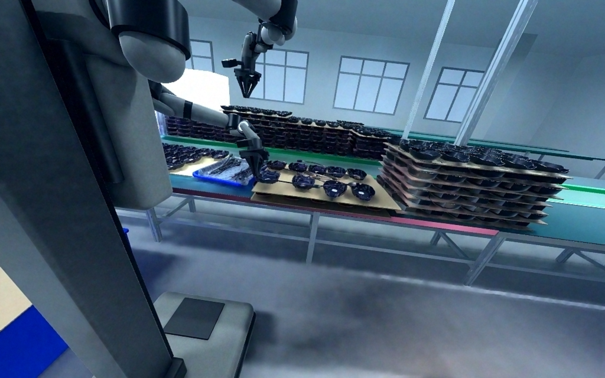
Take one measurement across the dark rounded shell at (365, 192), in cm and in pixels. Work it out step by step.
Actual size ~ 9.7 cm
Edges: (351, 190), (375, 194)
Apparent size = sqrt((375 - 351)**2 + (194 - 190)**2) = 24 px
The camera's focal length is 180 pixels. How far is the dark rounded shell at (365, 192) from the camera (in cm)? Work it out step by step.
Depth = focal length * actual size / apparent size = 180 * 9.7 / 24 = 72.7 cm
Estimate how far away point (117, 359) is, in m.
0.403
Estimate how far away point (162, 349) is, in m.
0.544
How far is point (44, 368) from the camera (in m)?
0.737
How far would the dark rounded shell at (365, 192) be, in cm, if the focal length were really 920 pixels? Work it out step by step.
Depth = focal length * actual size / apparent size = 920 * 9.7 / 24 = 371.8 cm
